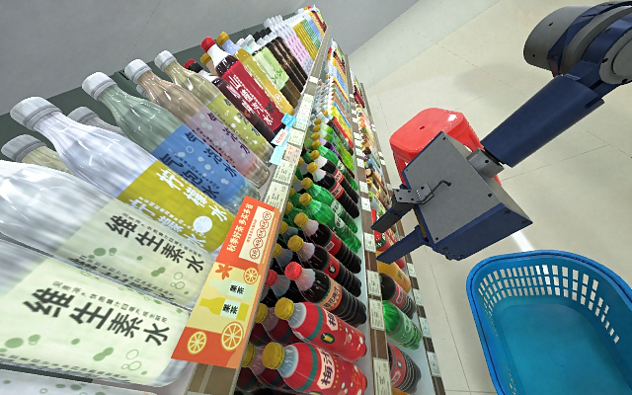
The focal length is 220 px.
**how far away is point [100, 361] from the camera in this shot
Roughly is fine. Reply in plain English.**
Point [100, 361] sits 16 centimetres from the camera.

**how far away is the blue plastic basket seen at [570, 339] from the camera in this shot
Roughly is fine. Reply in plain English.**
The blue plastic basket seen at [570, 339] sits 64 centimetres from the camera.

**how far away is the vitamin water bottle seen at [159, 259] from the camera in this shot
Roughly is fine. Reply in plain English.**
The vitamin water bottle seen at [159, 259] sits 21 centimetres from the camera.

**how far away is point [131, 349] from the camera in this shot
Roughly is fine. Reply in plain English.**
Point [131, 349] sits 17 centimetres from the camera.

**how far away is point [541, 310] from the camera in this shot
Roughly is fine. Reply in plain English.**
Point [541, 310] sits 71 centimetres from the camera.

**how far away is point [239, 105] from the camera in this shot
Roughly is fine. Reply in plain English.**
Point [239, 105] sits 43 centimetres from the camera.

